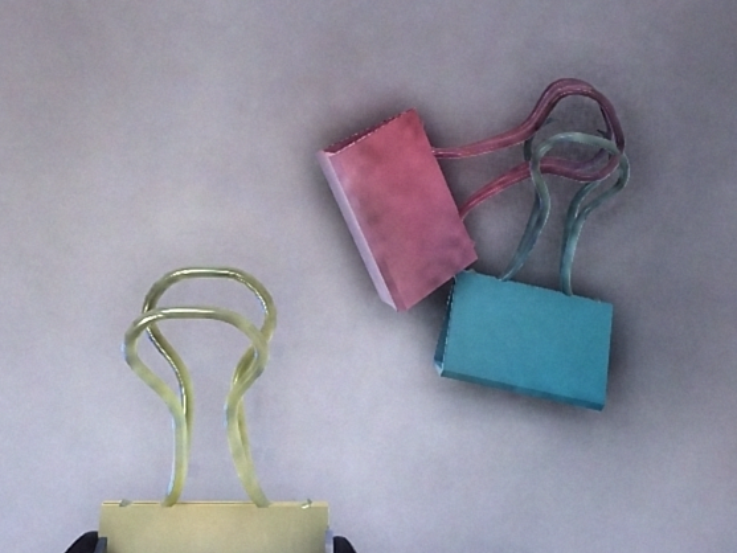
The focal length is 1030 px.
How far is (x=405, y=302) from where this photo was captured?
0.133 meters

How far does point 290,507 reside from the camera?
10.1cm

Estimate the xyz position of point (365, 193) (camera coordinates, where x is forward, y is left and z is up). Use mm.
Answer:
(130, 0, 10)

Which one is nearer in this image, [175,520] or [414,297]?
[175,520]

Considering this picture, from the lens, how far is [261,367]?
0.299 feet

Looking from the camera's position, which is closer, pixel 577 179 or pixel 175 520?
pixel 175 520

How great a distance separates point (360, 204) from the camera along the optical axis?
0.426 ft

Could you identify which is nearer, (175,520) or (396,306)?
(175,520)

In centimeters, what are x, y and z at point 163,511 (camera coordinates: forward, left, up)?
(10.1, 2.0, -2.3)

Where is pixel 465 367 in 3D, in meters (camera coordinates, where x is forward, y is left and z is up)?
(0.136, -0.013, -0.012)

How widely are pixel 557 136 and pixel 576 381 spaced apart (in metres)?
0.033

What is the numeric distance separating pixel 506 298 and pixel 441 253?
1.2cm

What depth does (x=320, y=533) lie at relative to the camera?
0.330 ft

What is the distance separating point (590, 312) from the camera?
142 mm

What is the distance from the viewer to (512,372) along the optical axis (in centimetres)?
13.7

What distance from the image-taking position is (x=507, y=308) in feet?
0.460

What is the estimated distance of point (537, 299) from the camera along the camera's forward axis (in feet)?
0.464

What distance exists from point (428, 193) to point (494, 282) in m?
0.016

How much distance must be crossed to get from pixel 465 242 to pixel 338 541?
0.052 meters
